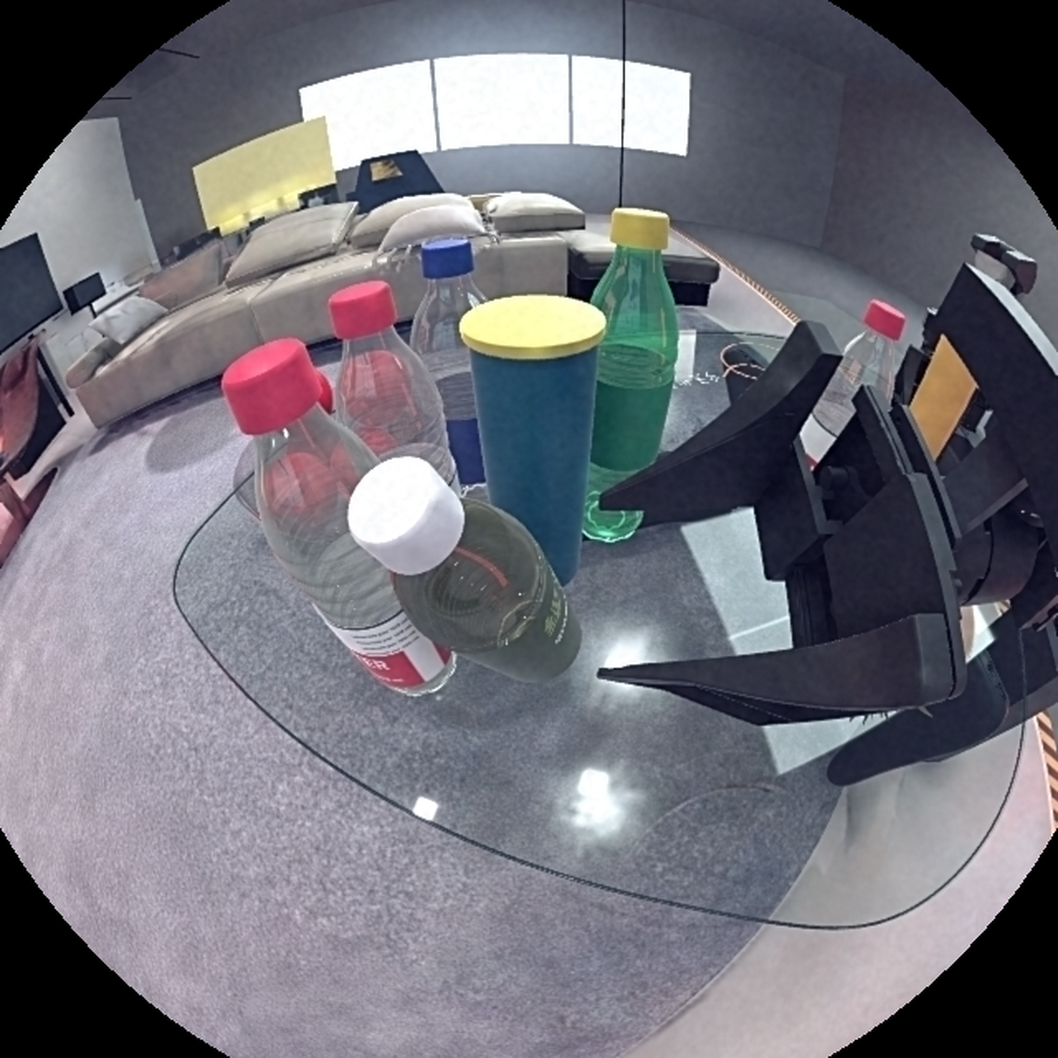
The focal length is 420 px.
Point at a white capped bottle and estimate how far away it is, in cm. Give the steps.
Pixel: (536, 635)
Edge pixels: (449, 651), (542, 551)
Size in the image = sqrt((542 - 449)^2 + (651 - 551)^2) = 137 px
Actual size: about 5.6 cm
Distance = focal length * actual size / size in the image = 420 * 5.6 / 137 = 17.2 cm
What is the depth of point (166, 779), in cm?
47.7
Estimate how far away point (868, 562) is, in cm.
9.6
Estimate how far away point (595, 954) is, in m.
0.355
